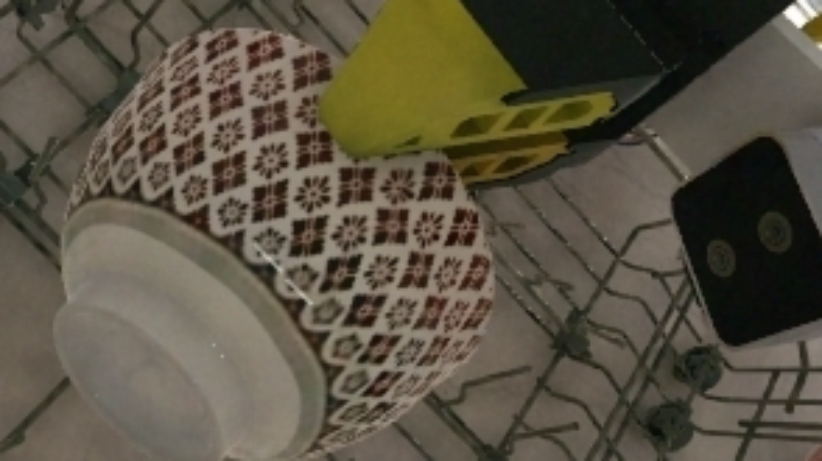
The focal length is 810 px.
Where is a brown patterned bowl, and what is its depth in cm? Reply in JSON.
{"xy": [185, 230], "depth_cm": 16.4}
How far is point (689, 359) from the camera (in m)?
0.586
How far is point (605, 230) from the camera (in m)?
0.611
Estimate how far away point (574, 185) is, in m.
0.609
